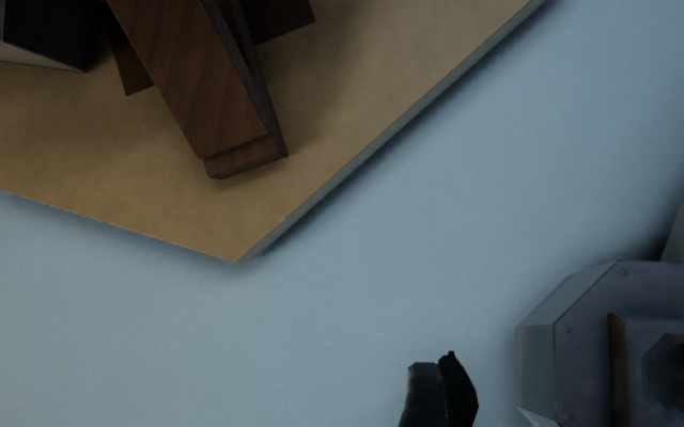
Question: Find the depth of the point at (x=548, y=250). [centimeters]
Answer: I'd estimate 14.9 cm.

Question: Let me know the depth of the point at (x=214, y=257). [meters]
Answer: I'd estimate 0.164 m.

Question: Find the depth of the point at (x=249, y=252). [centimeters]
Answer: About 15.0 cm from the camera.

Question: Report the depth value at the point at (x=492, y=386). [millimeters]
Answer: Depth: 151 mm.

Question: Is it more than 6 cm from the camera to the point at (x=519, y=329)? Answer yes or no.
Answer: yes

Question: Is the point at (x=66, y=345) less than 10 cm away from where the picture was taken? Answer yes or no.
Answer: no

